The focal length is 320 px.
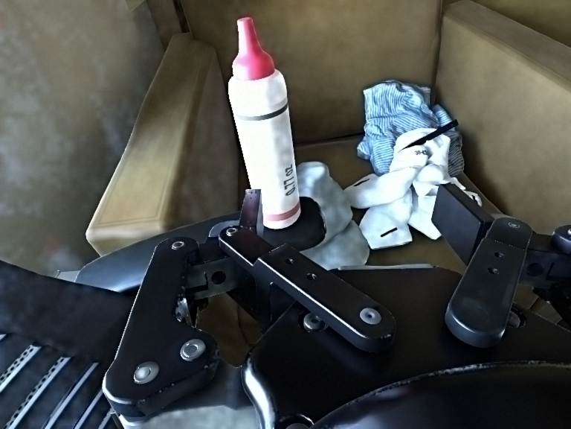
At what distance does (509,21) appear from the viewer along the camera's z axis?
2.161ft

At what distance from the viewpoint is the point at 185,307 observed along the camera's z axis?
0.309 feet

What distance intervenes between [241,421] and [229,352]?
0.60 metres

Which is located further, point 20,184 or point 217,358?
point 20,184

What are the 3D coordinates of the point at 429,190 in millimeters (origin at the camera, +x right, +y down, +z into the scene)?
(266, -45, 589)

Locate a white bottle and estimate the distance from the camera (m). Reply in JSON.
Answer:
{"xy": [267, 119], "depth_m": 0.211}

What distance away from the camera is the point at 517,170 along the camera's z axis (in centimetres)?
58.9

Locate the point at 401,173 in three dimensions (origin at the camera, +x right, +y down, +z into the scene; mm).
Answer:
(226, -79, 620)

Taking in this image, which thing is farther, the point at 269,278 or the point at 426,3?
the point at 426,3

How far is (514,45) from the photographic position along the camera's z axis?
578mm

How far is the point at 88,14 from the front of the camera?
60.1 cm

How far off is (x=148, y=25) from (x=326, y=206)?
0.71 metres

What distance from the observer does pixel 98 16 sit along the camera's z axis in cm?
63.3

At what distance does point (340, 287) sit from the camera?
3.26 inches

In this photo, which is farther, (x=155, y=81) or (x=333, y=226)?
(x=155, y=81)

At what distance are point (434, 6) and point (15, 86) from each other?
83.5 cm

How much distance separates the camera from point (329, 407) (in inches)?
2.46

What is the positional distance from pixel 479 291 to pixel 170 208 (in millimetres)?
364
